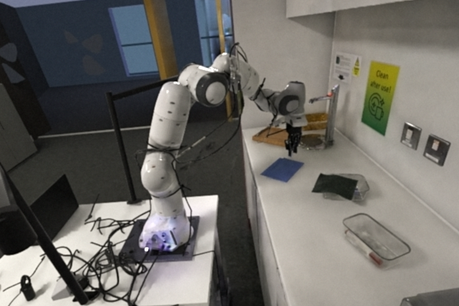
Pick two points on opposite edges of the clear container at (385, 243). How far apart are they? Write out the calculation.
Actual size ≈ 10.8 cm
Edges: (361, 252), (384, 226)
Size in pixels = √((384 - 361)² + (252 - 226)²) = 35 px
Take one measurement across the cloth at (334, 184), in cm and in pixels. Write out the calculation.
Actual size ≈ 14.0 cm
Edges: (316, 181), (354, 189)
Size in pixels = √((354 - 316)² + (189 - 181)²) = 39 px
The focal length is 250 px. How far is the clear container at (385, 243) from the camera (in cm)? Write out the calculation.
Depth = focal length · actual size / size in pixels = 250 · 10.8 / 35 = 77.1 cm
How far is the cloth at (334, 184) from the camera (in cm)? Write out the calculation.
Depth = focal length · actual size / size in pixels = 250 · 14.0 / 39 = 89.7 cm
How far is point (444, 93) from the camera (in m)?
0.775
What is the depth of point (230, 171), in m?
2.997
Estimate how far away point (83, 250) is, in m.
1.048
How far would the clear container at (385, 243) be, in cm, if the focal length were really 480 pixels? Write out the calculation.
Depth = focal length · actual size / size in pixels = 480 · 10.8 / 35 = 148.1 cm
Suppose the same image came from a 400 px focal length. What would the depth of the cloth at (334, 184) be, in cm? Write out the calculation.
Depth = focal length · actual size / size in pixels = 400 · 14.0 / 39 = 143.6 cm
